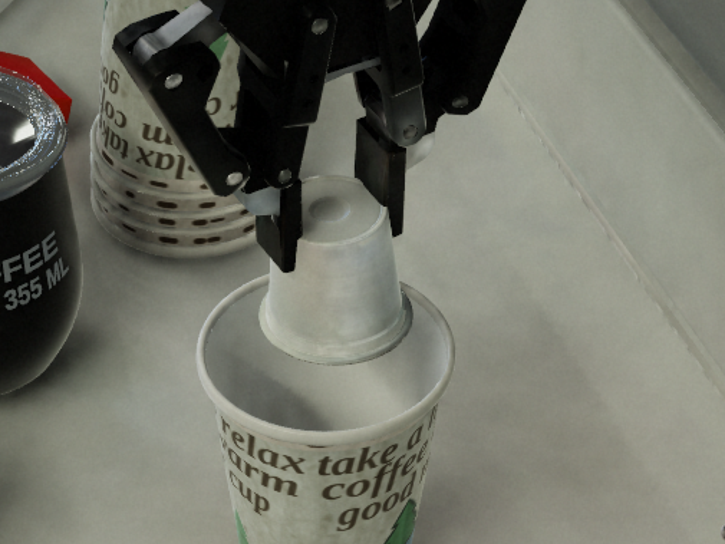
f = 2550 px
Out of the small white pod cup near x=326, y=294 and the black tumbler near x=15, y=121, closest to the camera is the small white pod cup.
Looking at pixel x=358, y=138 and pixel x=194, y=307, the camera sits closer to pixel x=358, y=138.
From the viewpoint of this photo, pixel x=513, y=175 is 114.0cm away.
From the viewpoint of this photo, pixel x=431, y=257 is 109.6cm away.
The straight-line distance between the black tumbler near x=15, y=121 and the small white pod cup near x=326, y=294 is 21.1cm.
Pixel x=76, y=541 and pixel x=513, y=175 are 28.7cm apart.
